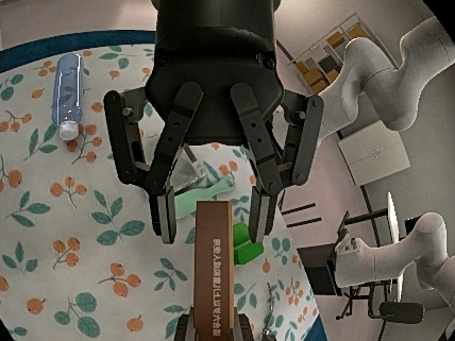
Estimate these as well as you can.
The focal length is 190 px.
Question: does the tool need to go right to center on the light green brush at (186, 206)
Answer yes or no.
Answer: no

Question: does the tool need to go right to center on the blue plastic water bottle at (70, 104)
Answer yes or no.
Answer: no

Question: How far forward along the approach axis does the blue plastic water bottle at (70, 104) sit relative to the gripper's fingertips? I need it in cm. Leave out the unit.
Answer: 13

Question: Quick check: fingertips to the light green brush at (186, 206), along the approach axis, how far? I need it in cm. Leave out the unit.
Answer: 20

